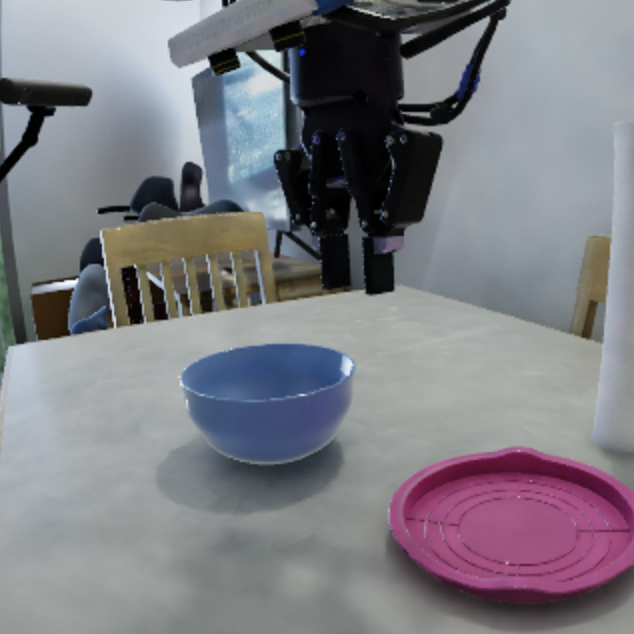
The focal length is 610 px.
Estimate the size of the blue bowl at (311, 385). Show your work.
Physical size ≈ 13.4 cm
Opposite edges: (186, 404), (352, 404)
Size in the image = 352 - 186 = 166 px
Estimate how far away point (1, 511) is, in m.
0.423
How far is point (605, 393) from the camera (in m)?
0.487
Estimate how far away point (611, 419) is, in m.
0.484
